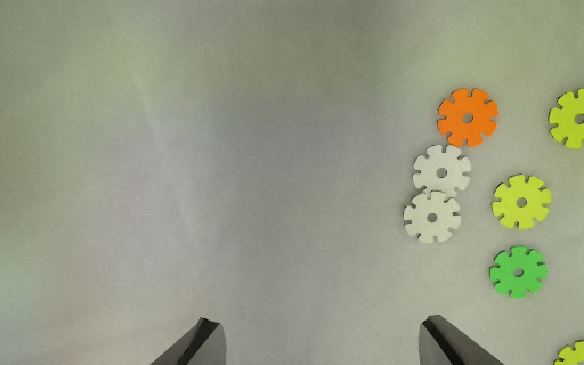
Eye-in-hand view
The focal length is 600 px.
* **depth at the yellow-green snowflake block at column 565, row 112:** 31.8 centimeters
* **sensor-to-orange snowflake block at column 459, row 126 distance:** 32.3 centimeters
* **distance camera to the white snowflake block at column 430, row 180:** 33.2 centimeters
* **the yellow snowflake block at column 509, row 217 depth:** 33.6 centimeters
